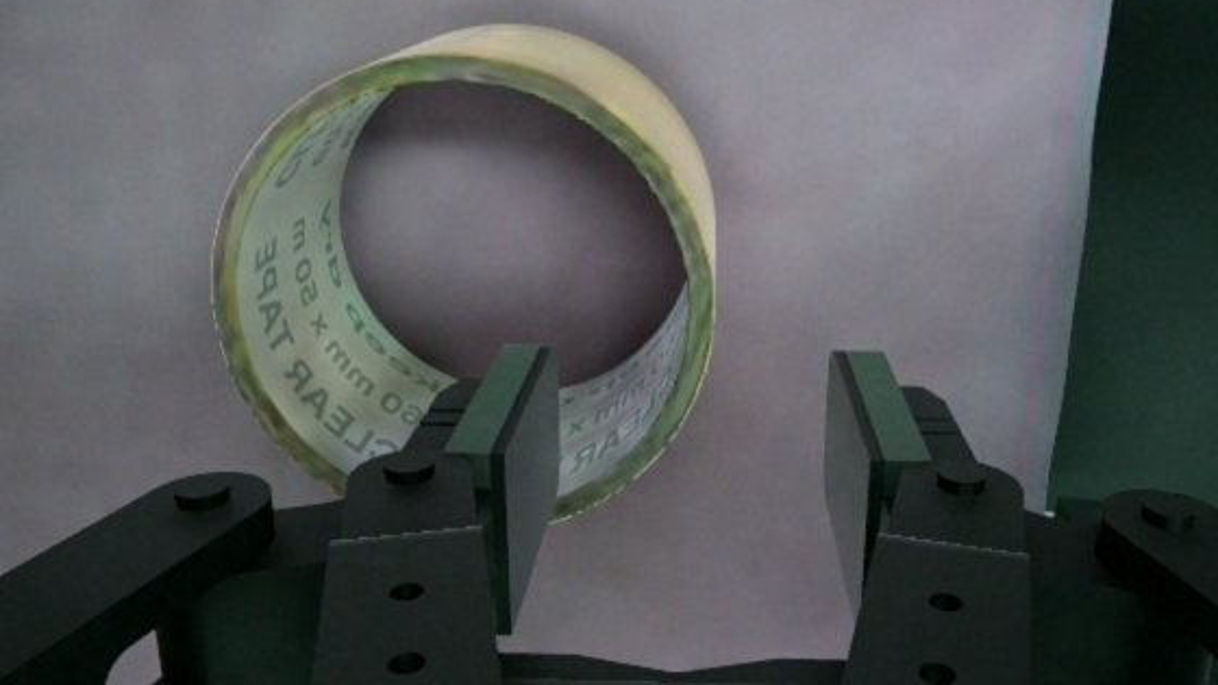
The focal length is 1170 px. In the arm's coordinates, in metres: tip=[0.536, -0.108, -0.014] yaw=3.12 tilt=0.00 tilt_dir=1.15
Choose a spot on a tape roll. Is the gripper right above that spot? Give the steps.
Tape roll: at (301, 277)
Going straight down, the gripper lands at: (696, 313)
Error right in the image ≈ -0.080 m
Error up in the image ≈ -0.004 m
Image right, in the arm's axes = (cos(yaw), sin(yaw)) = (cos(3.12), sin(3.12)) = (-1.000, 0.022)
Image up, in the arm's axes = (-sin(yaw), cos(yaw)) = (-0.022, -1.000)
Move = error right × image right + error up × image up = -0.080 × (-1.000, 0.022) + (-0.004) × (-0.022, -1.000) = (0.080, 0.002) m
Target = tip + move = (0.536, -0.108) + (0.080, 0.002) = (0.616, -0.106) m
Distance to move = √(0.080² + 0.002²) = 0.080 m
Lined up (within 0.02 m)? 0.080 ≥ 0.02, so no
